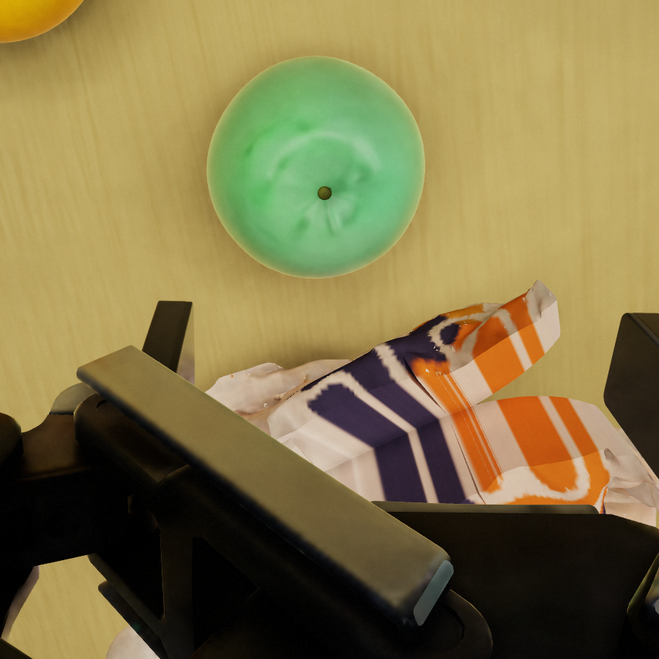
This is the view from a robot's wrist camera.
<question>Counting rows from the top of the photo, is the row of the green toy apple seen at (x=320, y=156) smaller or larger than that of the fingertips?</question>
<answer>The row number is smaller for the green toy apple seen at (x=320, y=156).</answer>
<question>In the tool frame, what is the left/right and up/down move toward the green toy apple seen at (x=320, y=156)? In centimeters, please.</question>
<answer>The gripper should go 1.1 centimeters left and 1.3 centimeters up.</answer>
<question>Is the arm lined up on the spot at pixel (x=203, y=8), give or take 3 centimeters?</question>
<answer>No</answer>
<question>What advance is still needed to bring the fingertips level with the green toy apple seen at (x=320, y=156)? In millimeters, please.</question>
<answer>I'd say 94 millimeters.</answer>
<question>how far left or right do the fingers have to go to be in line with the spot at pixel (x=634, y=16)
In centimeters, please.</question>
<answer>11.4 centimeters right, roughly.</answer>
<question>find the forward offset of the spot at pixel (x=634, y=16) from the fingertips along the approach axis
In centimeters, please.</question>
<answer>Around 16.7 centimeters forward.</answer>
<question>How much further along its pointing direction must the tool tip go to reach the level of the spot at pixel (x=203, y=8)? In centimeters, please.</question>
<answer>Looks like 16.8 centimeters.</answer>
